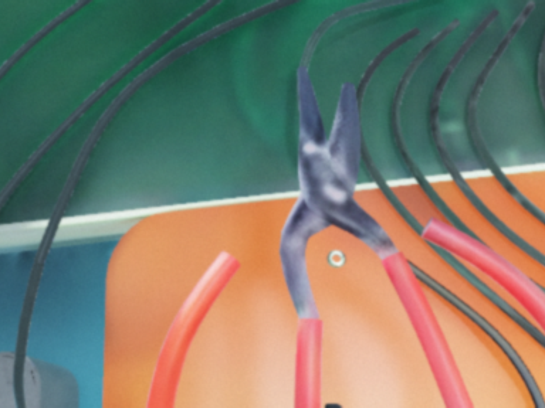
the red handled scissors located at <327, 193> distance to camera	132 millimeters
point <393, 339> farther than point <477, 242> by	71 millimeters
camera range to point <442, 371>	116 millimeters
point <469, 241> z-depth	128 millimeters
point <125, 75> compared to point <542, 346>, nearer	Point <542, 346>
camera depth of point <510, 40>	250 millimeters
distance between the red handled scissors located at <327, 193> and point <442, 371>	48 millimeters
